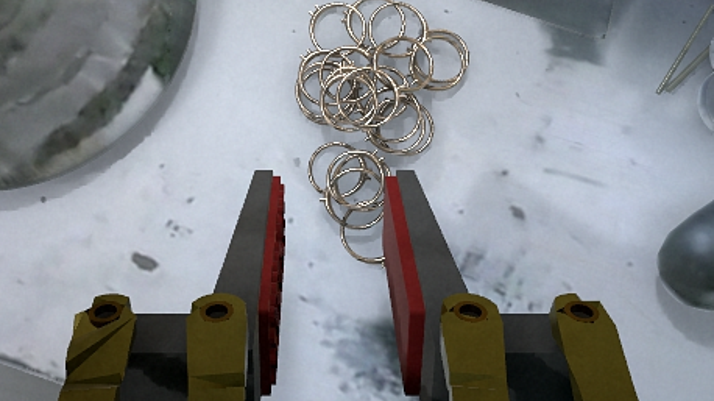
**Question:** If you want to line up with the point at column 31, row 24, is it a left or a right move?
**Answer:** Compared with the jaws, the point at column 31, row 24 is off to the left.

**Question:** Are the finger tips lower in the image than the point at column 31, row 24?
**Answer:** Yes.

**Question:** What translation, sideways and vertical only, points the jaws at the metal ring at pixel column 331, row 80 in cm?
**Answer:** In its own frame, the gripper should go toward the metal ring at pixel column 331, row 80 by 0.0 cm to the left and 1.9 cm up.

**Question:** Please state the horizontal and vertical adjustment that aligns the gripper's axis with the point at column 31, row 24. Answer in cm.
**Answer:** The sideways and vertical offset from the gripper's axis to the point at column 31, row 24 is 9.3 cm to the left and 3.6 cm up.

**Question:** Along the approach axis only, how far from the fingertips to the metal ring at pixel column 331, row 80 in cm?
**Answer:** Counting only the direction the gripper points, the metal ring at pixel column 331, row 80 is ahead of the jaw tips by 5.0 cm.

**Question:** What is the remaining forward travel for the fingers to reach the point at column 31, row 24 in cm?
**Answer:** The axial distance from the jaws to the point at column 31, row 24 is 5.5 cm.

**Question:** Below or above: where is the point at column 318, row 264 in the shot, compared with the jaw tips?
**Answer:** The point at column 318, row 264 appears below the jaw tips in the shot.

